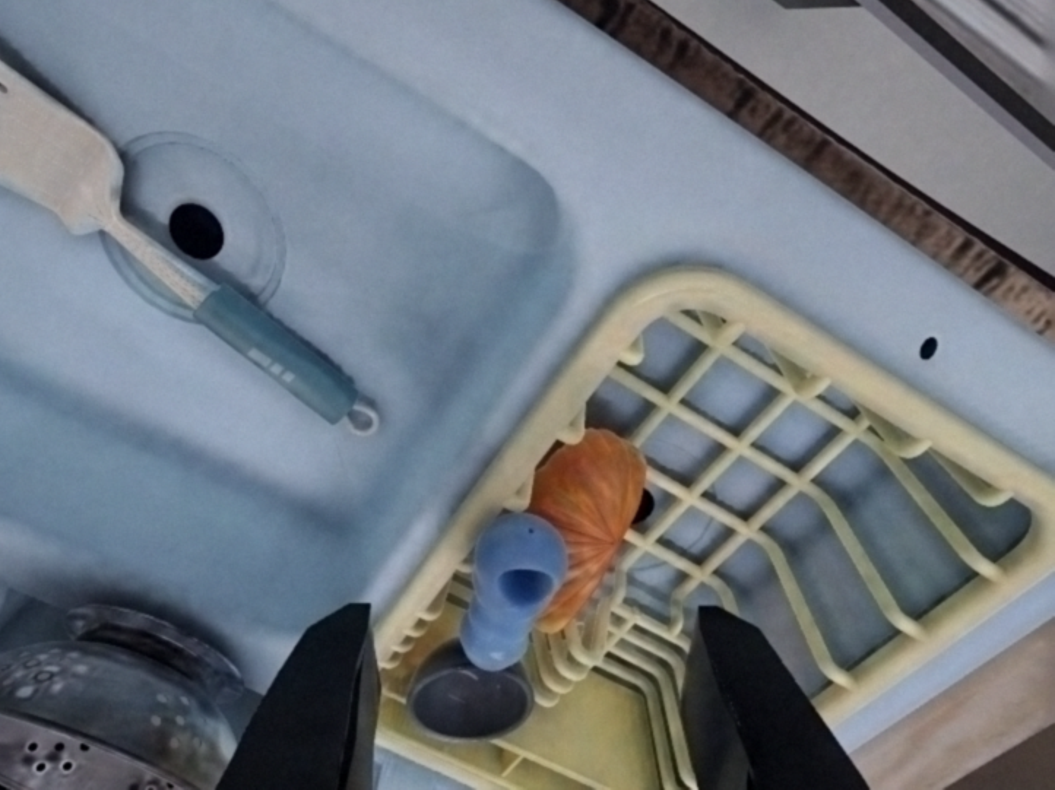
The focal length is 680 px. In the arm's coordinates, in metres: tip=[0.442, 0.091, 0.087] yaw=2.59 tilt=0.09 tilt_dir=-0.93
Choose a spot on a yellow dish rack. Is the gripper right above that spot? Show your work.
Yellow dish rack: pixel (573, 719)
Spot straight below the gripper: (542, 419)
Gap right in the picture ≈ 0.015 m
Gap up in the picture ≈ -0.118 m
Picture right, in the arm's axes = (cos(yaw), sin(yaw)) = (cos(2.59), sin(2.59)) = (-0.852, 0.524)
Picture up, in the arm's axes = (-sin(yaw), cos(yaw)) = (-0.524, -0.852)
Move = gap right × picture right + gap up × picture up = 0.015 × (-0.852, 0.524) + (-0.118) × (-0.524, -0.852) = (0.049, 0.108) m
New position = tip + move = (0.442, 0.091) + (0.049, 0.108) = (0.491, 0.199) m
Length of the move = √(0.049² + 0.108²) = 0.119 m
Lined up (within 0.02 m)? 0.119 ≥ 0.02, so no
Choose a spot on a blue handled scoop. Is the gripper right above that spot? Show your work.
Blue handled scoop: pixel (468, 687)
Spot straight below the gripper: (542, 419)
Gap right in the picture ≈ -0.020 m
Gap up in the picture ≈ -0.089 m
Picture right, in the arm's axes = (cos(yaw), sin(yaw)) = (cos(2.59), sin(2.59)) = (-0.852, 0.524)
Picture up, in the arm's axes = (-sin(yaw), cos(yaw)) = (-0.524, -0.852)
Move = gap right × picture right + gap up × picture up = -0.020 × (-0.852, 0.524) + (-0.089) × (-0.524, -0.852) = (0.064, 0.065) m
New position = tip + move = (0.442, 0.091) + (0.064, 0.065) = (0.506, 0.156) m
Length of the move = √(0.064² + 0.065²) = 0.091 m
Lined up (within 0.02 m)? 0.091 ≥ 0.02, so no
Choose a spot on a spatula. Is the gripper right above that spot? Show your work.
Spatula: pixel (31, 132)
Spot straight below the gripper: (542, 419)
Gap right in the picture ≈ -0.153 m
Gap up in the picture ≈ 0.071 m
Picture right, in the arm's axes = (cos(yaw), sin(yaw)) = (cos(2.59), sin(2.59)) = (-0.852, 0.524)
Picture up, in the arm's axes = (-sin(yaw), cos(yaw)) = (-0.524, -0.852)
Move = gap right × picture right + gap up × picture up = -0.153 × (-0.852, 0.524) + 0.071 × (-0.524, -0.852) = (0.093, -0.141) m
New position = tip + move = (0.442, 0.091) + (0.093, -0.141) = (0.535, -0.050) m
Length of the move = √(0.093² + (-0.141)²) = 0.169 m
Lined up (within 0.02 m)? 0.169 ≥ 0.02, so no
